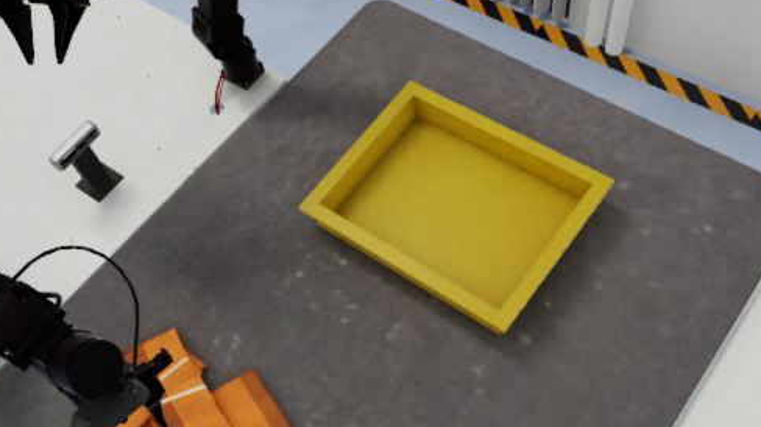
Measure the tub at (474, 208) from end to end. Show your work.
Physical size ≈ 35.6 cm
Edge pixels: (358, 137), (558, 258)
Size in the image = sqrt((558 - 358)^2 + (258 - 137)^2) = 234 px
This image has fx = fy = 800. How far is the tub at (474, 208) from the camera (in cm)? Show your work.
Distance from the camera = focal length * physical size / size in the image = 800 * 35.6 / 234 = 121.7 cm
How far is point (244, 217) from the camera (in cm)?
125.3
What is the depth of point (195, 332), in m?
1.17
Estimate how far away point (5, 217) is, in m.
1.31
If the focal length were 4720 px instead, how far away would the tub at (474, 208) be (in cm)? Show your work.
Distance from the camera = focal length * physical size / size in the image = 4720 * 35.6 / 234 = 718.1 cm
